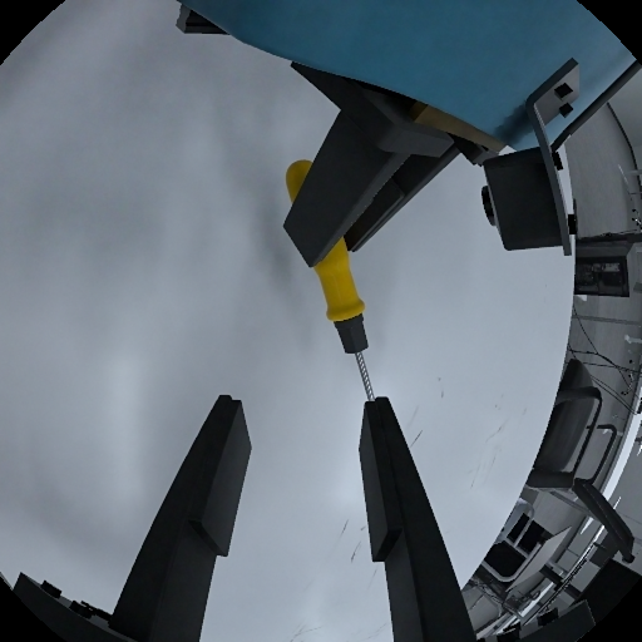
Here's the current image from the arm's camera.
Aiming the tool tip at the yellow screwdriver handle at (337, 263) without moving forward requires 1.3 cm to the right and 3.8 cm up.
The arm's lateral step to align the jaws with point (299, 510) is 1.3 cm to the left.
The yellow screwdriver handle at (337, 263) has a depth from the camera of 12.1 cm.
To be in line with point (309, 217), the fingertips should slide 0.1 cm to the right.
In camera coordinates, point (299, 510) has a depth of 19.7 cm.
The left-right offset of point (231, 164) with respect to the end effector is 5.3 cm to the left.
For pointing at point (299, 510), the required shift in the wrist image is down.
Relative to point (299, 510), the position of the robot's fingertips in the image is higher.
